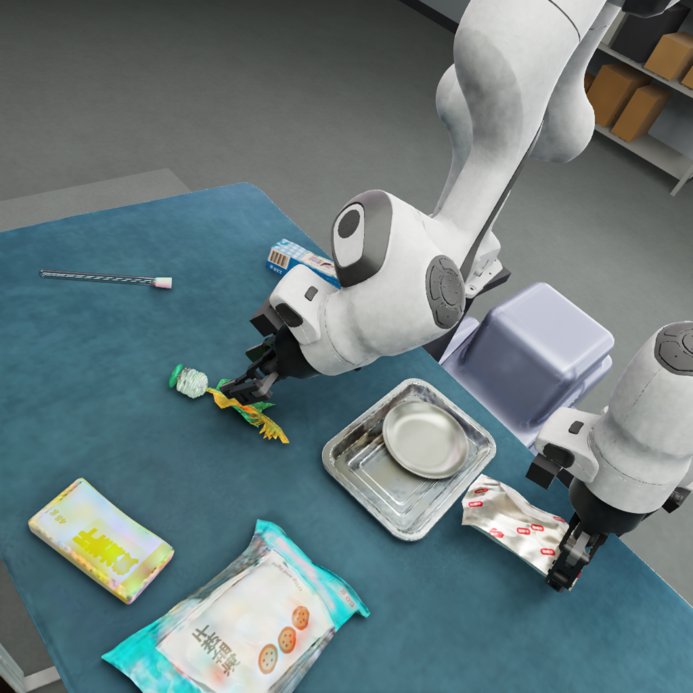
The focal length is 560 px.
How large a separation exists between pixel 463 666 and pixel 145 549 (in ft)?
1.285

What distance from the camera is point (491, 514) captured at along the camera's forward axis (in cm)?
68.1

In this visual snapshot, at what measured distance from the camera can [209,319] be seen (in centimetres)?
91.2

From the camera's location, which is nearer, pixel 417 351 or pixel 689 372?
pixel 689 372

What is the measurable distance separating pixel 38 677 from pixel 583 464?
1.177m

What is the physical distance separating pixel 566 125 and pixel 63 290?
817mm

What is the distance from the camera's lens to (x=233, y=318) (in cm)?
92.7

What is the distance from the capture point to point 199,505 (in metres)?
0.700

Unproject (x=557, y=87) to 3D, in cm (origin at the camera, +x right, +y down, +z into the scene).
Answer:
(29.6, -36.4, 78.1)

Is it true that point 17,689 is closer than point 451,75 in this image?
No

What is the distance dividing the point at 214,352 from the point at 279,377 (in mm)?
244

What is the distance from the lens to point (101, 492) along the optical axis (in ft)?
2.235

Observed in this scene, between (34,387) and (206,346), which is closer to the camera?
(34,387)

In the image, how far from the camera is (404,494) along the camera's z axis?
0.778 m

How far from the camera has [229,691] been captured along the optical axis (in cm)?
54.3

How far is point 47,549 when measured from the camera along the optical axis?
62.4cm

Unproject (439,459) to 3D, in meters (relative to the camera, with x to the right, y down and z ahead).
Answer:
(0.139, 0.169, 0.833)
